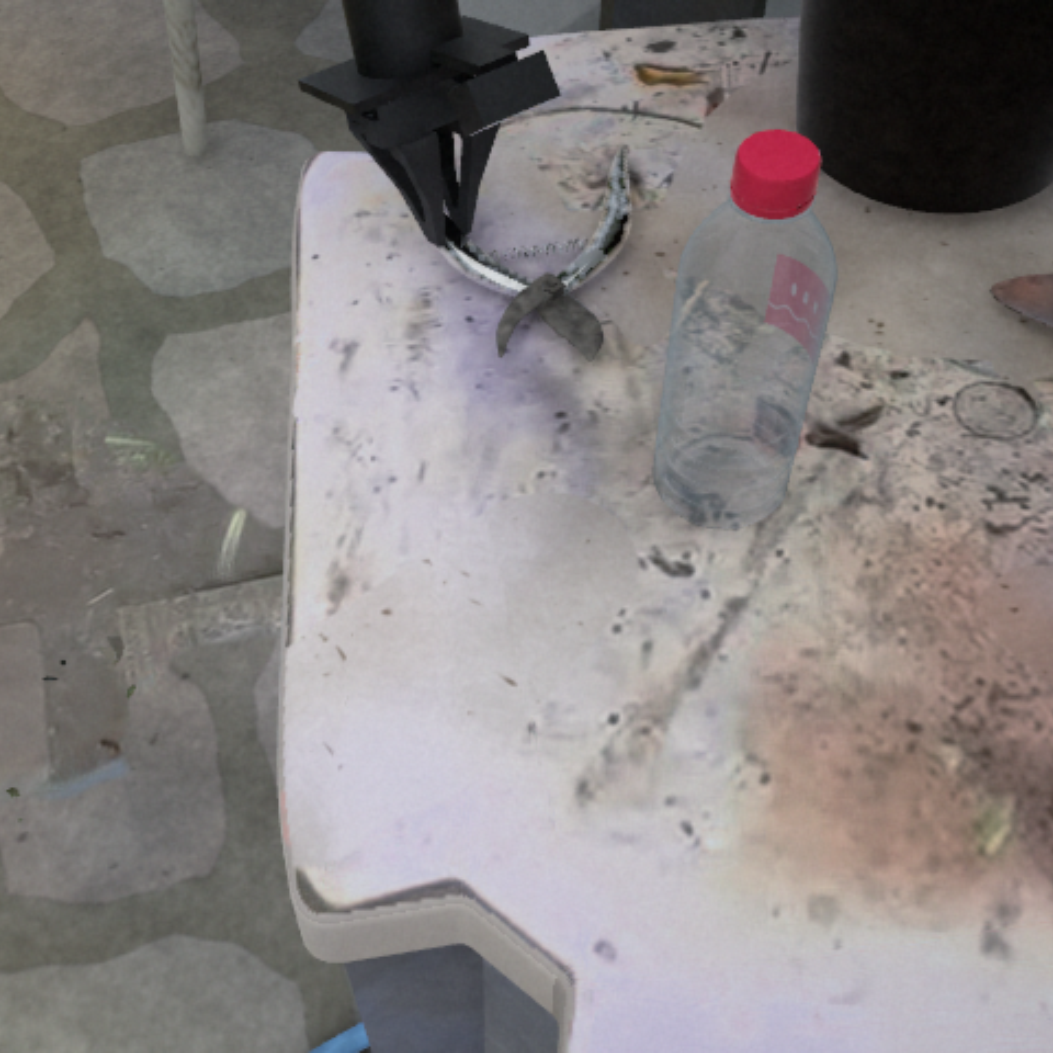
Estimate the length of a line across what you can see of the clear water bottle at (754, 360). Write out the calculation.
Actual span ≈ 6.1 cm
Endpoints: (666, 349), (815, 368)
Span in the image = √((815 - 666)² + (368 - 349)²) = 150 px
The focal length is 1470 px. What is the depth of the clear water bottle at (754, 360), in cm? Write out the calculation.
Depth = focal length · actual span / span in the image = 1470 · 6.1 / 150 = 59.8 cm
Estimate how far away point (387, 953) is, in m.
0.616
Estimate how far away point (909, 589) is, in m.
0.660
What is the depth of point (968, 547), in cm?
67.2
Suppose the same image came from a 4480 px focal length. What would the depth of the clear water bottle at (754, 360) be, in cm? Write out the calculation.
Depth = focal length · actual span / span in the image = 4480 · 6.1 / 150 = 182.2 cm
